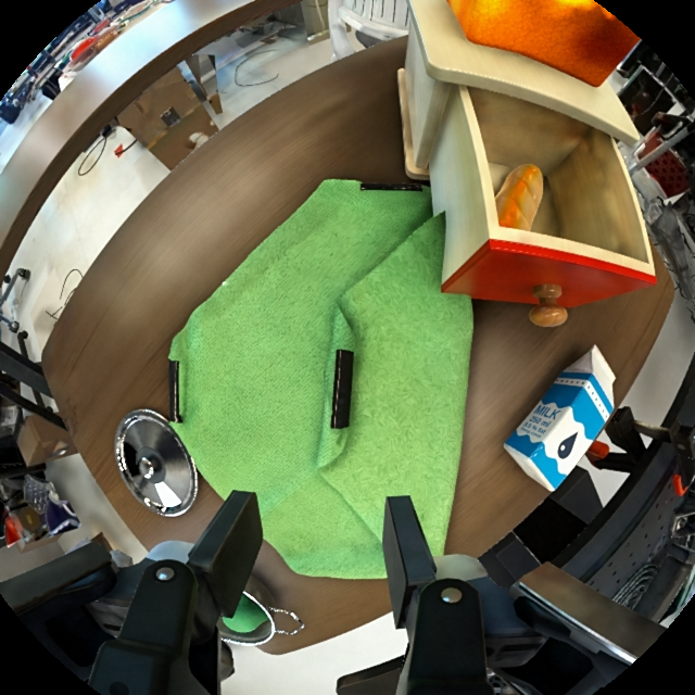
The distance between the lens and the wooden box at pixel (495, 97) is 114 millimeters.
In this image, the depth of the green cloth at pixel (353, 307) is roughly 193 millimeters.
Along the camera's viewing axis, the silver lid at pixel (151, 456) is 198 millimeters out.
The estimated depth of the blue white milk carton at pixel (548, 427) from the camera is 154 millimeters.
